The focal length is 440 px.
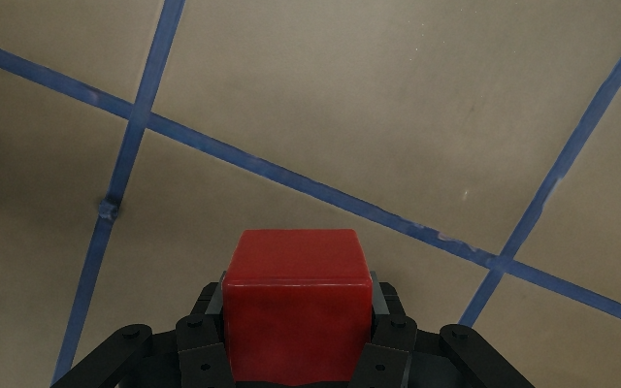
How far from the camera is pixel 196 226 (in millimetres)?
270

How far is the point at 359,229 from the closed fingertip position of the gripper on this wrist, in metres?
0.096

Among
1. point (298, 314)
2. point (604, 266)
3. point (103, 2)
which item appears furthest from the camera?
point (604, 266)

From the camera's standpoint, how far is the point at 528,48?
0.239m

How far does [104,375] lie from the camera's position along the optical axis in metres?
0.117

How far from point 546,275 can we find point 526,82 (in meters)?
0.123

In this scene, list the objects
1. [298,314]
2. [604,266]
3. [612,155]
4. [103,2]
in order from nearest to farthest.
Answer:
[298,314] < [103,2] < [612,155] < [604,266]

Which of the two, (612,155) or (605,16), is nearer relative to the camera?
(605,16)

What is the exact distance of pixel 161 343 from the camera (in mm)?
139

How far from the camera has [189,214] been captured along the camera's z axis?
268 mm

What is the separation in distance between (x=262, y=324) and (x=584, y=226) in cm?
22.5

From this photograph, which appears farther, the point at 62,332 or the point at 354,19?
the point at 62,332

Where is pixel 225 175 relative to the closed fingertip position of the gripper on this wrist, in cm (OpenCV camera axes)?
(-4.6, -5.4, 7.7)

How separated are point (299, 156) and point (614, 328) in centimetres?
23.9

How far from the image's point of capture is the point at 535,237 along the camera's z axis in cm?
27.2

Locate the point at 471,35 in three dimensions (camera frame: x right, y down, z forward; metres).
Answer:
(0.087, -0.086, 0.237)

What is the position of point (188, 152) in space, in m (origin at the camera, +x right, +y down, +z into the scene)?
(-0.071, -0.024, 0.256)

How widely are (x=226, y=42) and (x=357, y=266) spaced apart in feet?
0.502

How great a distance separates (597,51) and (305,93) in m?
0.162

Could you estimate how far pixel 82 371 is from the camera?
0.118m

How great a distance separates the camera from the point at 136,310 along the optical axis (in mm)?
287

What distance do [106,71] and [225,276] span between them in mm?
163

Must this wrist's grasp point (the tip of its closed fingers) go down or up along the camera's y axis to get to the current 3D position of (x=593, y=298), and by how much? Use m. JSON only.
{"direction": "down", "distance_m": 0.025}

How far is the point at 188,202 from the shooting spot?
10.44 inches

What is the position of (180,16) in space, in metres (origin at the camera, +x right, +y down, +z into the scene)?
(-0.070, -0.095, 0.235)

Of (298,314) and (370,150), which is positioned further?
(370,150)

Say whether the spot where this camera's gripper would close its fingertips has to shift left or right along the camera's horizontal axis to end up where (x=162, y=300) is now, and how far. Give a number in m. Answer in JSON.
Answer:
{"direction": "left", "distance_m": 0.092}
